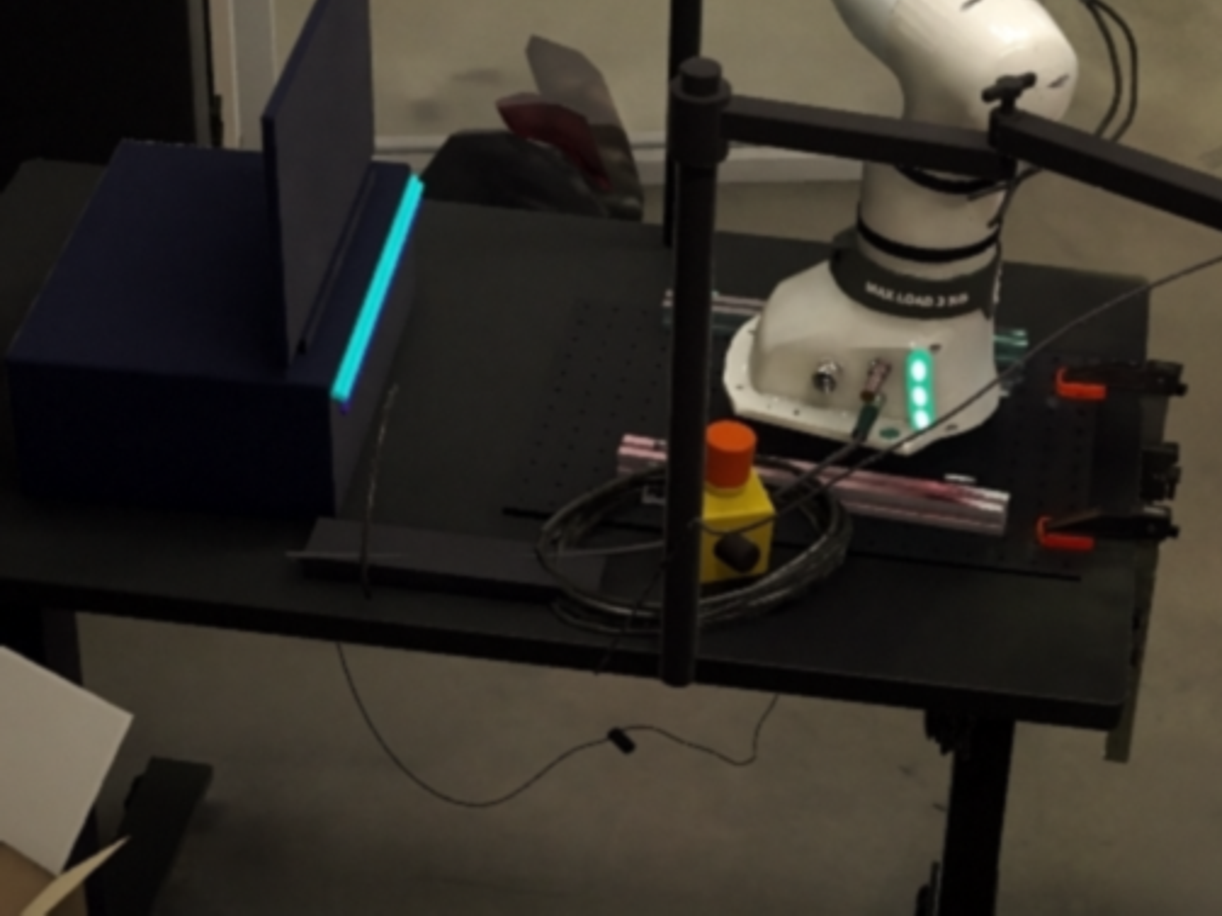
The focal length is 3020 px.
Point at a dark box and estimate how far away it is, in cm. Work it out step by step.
Position in the image: (193, 358)
Edge pixels: (102, 174), (415, 283)
Span in the image = √((415 − 102)² + (283 − 174)²) = 331 px
Real span ≈ 27.6 cm
Depth = focal length × real span ÷ span in the image = 3020 × 27.6 ÷ 331 = 251.8 cm
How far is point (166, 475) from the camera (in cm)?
233.9
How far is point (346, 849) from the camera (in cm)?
319.1
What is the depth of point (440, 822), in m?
3.23
